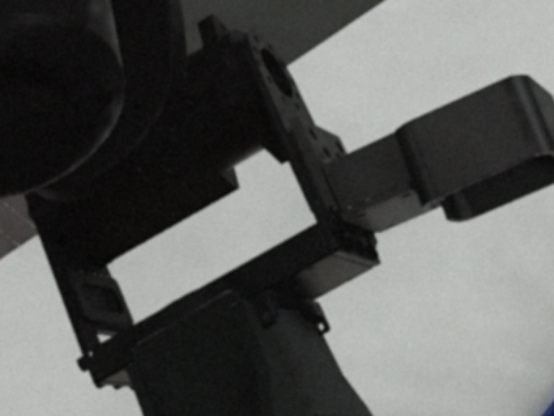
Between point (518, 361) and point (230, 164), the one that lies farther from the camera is point (518, 361).
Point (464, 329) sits 835 millimeters from the camera.
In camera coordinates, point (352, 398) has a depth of 554 millimeters.
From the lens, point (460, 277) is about 859 millimeters away.
